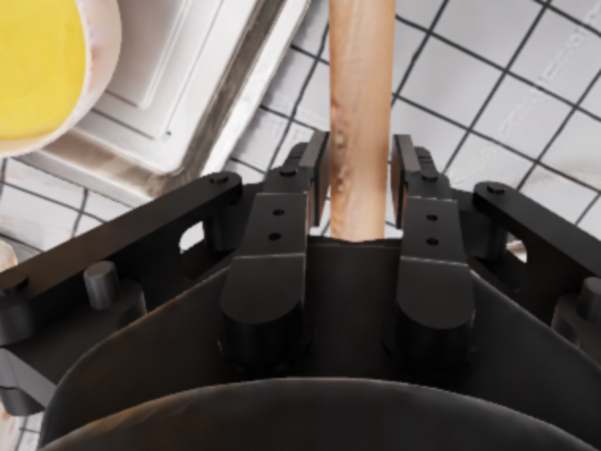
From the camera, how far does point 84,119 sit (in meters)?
0.241

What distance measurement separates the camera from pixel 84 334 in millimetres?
84

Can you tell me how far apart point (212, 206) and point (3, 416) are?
30.2 centimetres

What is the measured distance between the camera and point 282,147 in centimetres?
23.0

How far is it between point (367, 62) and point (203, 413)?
111 millimetres

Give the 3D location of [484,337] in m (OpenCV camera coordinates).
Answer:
(0.031, 0.017, 0.065)

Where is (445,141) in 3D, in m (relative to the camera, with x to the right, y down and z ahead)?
(0.086, -0.050, 0.210)

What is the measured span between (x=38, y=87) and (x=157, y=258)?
139 mm

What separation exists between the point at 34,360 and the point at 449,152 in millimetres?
197

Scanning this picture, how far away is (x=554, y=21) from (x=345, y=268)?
0.598 ft

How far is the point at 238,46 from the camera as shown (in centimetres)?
20.0

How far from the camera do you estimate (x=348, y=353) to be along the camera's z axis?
66 millimetres

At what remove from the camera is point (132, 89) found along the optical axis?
224 mm

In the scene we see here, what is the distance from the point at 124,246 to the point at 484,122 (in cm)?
18.7

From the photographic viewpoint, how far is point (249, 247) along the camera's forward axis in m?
0.080

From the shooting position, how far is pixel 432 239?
7.8 centimetres

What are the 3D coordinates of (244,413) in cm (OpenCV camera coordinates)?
(-0.3, 1.1, 3.0)

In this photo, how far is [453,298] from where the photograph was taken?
0.061 meters
